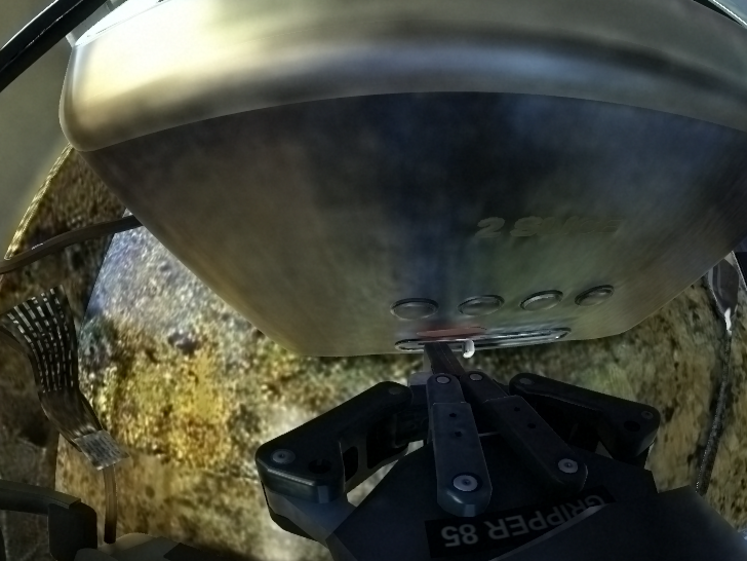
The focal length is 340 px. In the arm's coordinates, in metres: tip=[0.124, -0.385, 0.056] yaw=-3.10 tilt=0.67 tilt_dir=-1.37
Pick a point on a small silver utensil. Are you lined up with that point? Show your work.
Small silver utensil: pixel (722, 294)
Going straight down, the gripper lands at: (430, 374)
Error right in the image ≈ 0.269 m
Error up in the image ≈ 0.027 m
Image right, in the arm's axes = (cos(yaw), sin(yaw)) = (cos(-3.10), sin(-3.10)) = (-0.999, -0.042)
Image up, in the arm's axes = (-sin(yaw), cos(yaw)) = (0.042, -0.999)
Move = error right · image right + error up · image up = 0.269 · (-0.999, -0.042) + 0.027 · (0.042, -0.999) = (-0.268, -0.038) m
Target = tip + move = (0.124, -0.385) + (-0.268, -0.038) = (-0.144, -0.423) m
Distance to move = √((-0.268)² + (-0.038)²) = 0.271 m
Lined up (within 0.02 m)? 0.271 ≥ 0.02, so no
